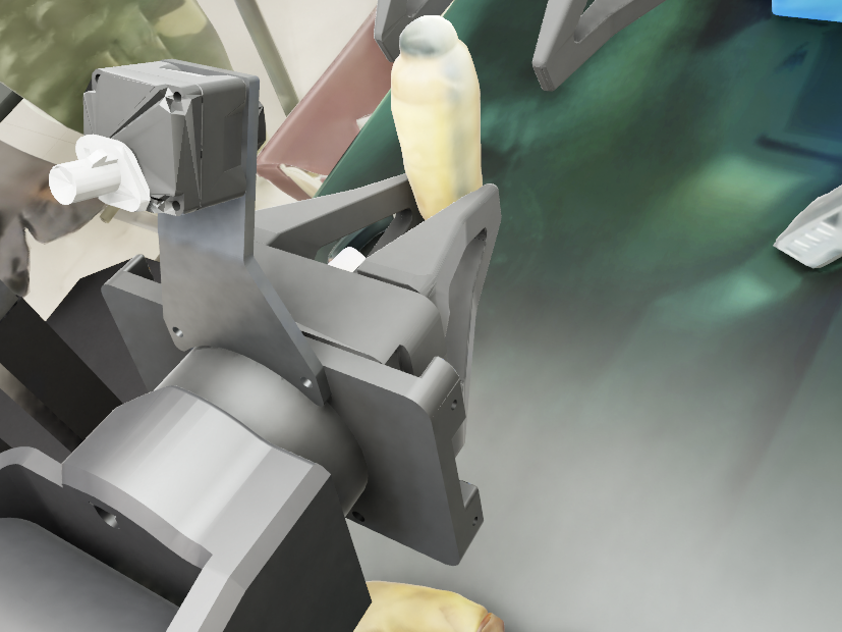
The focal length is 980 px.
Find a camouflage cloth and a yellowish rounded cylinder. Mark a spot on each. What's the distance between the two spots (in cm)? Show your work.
Camouflage cloth: pixel (43, 18), depth ≈ 107.0 cm
Yellowish rounded cylinder: pixel (421, 83), depth ≈ 27.4 cm
Difference in the image plane ≈ 42.3 cm
Depth difference = 107.0 - 27.4 = 79.6 cm
Total distance = √(difference in the image plane² + depth difference²) = √(42.3² + 79.6²) = 90.1 cm
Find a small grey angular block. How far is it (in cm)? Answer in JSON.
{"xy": [820, 240], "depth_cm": 49.3}
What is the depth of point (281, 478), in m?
0.203
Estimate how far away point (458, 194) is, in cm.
29.3
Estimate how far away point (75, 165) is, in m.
0.179
